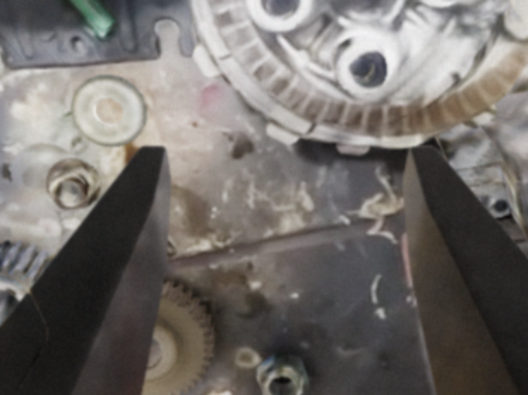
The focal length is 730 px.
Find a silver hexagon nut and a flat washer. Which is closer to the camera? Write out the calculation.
Silver hexagon nut: pixel (281, 368), depth ≈ 31.1 cm
Flat washer: pixel (132, 131), depth ≈ 28.1 cm
Compare the depths: 28.1 < 31.1
Closer: flat washer
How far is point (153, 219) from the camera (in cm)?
10.6
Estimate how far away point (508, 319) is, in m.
0.09
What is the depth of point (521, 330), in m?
0.09
